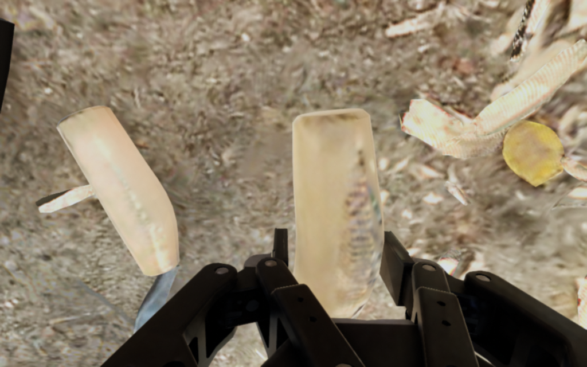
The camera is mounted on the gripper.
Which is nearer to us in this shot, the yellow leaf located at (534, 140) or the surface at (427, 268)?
The surface at (427, 268) sits closer.
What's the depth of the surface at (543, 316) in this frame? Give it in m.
0.094 m from the camera.
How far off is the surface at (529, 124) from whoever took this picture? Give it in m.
It's 0.206 m away.
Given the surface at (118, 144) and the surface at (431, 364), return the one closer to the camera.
The surface at (431, 364) is closer.
